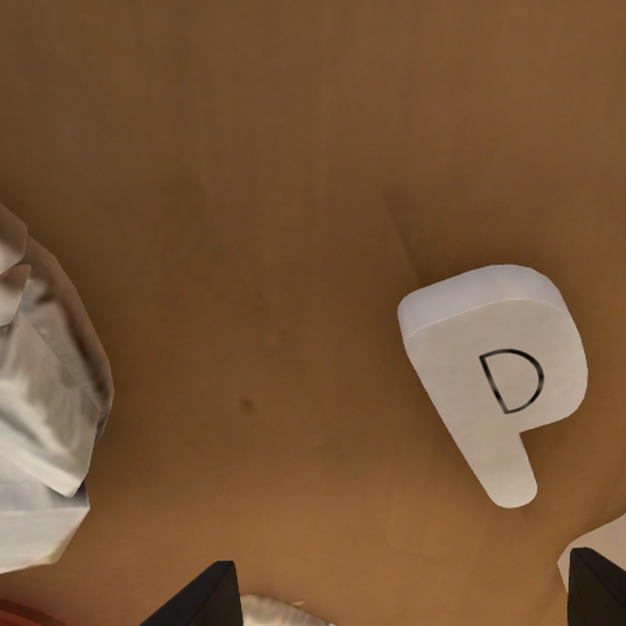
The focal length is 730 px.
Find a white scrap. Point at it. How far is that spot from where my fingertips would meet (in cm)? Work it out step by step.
Where the fingertips would meet: pixel (402, 587), depth: about 11.1 cm
White scrap: pixel (18, 398), depth: about 10.8 cm
Ahead = object depth - fingertip depth = 10.8 - 11.1 = -0.3 cm
Right of the fingertips: about -5.7 cm
Down from the fingertips: about -2.9 cm
Distance = sqrt(ahead^2 + right^2 + down^2) = sqrt((-0.3)^2 + (-5.7)^2 + (-2.9)^2) = 6.4 cm
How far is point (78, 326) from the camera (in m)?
0.12
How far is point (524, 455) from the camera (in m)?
0.15
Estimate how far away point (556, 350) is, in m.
0.13
